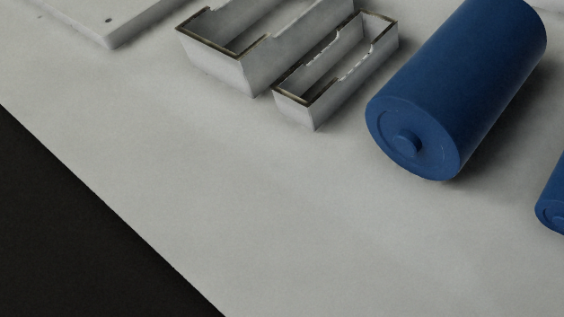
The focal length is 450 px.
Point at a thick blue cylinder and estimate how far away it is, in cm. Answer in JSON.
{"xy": [455, 101], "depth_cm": 12.2}
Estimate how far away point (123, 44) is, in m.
0.215
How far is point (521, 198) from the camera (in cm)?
13.3
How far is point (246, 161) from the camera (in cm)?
15.7
